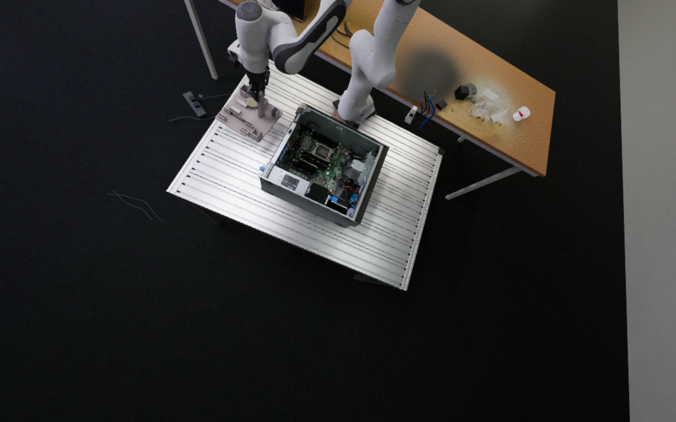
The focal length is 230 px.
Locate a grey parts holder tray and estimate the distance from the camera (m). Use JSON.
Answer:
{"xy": [260, 125], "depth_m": 1.056}

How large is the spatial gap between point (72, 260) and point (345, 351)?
193.3 centimetres

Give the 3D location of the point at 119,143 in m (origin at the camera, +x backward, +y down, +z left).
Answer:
(-1.695, -0.500, 1.614)

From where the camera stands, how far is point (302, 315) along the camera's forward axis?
171.7 centimetres

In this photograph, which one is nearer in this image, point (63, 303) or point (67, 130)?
point (63, 303)

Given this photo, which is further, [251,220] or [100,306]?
[100,306]

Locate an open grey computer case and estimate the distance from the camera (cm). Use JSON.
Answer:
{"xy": [279, 173], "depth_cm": 95.7}

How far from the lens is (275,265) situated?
175.4 centimetres

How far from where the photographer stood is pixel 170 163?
174.5 centimetres

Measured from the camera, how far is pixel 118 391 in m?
1.379

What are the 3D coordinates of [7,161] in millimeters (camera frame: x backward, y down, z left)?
(-1512, -329, 2180)

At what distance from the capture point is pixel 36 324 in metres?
1.363

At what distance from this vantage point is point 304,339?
1682mm

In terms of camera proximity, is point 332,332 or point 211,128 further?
point 332,332

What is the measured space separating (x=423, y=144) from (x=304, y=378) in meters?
1.772

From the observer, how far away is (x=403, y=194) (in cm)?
126.4

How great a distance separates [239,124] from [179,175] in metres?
0.347

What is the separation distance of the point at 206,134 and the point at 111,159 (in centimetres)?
116.3

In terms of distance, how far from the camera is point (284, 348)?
64.53 inches
